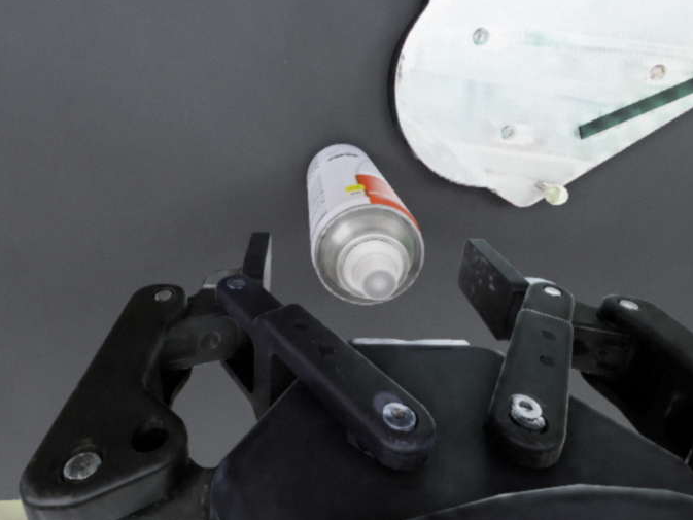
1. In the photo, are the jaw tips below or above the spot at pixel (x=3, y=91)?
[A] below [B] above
[A]
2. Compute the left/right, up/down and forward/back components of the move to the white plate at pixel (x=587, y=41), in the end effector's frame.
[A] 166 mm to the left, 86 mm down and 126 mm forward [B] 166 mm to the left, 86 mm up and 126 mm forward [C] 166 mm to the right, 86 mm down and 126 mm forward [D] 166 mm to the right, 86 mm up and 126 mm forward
[D]
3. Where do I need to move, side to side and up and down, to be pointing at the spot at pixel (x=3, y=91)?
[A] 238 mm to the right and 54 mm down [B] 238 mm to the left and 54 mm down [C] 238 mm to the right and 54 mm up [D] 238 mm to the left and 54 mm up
[D]
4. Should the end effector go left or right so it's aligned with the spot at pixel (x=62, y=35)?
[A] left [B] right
[A]
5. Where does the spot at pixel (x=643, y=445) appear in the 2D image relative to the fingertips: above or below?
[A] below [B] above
[A]
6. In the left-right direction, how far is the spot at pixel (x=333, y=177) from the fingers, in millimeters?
7 mm to the left
